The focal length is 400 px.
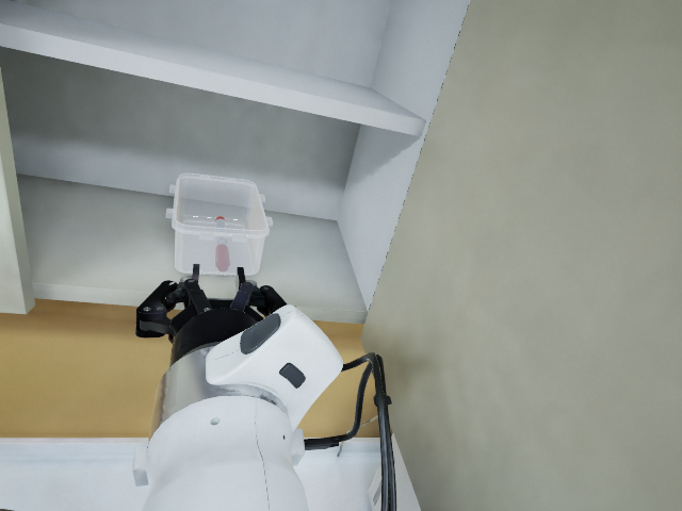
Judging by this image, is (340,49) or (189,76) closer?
(189,76)

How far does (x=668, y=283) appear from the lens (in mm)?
179

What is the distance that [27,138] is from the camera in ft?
2.06

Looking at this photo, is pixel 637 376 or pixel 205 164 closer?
pixel 637 376

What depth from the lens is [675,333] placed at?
0.572ft

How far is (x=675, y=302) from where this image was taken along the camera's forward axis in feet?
0.58

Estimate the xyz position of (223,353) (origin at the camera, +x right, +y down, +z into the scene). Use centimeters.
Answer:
(-7.5, 6.3, 25.5)

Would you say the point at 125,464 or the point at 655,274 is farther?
the point at 125,464

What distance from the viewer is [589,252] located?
0.22m

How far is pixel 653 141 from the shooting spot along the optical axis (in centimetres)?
19.2

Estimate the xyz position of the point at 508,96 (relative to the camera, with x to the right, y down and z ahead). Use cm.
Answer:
(12.6, -11.9, 29.8)

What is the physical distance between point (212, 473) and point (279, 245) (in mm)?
481

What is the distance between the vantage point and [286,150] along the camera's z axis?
704 millimetres

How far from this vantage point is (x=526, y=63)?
28.3 centimetres

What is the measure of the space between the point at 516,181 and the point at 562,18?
105 mm

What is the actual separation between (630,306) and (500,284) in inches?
3.75

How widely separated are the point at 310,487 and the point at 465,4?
43.17 inches
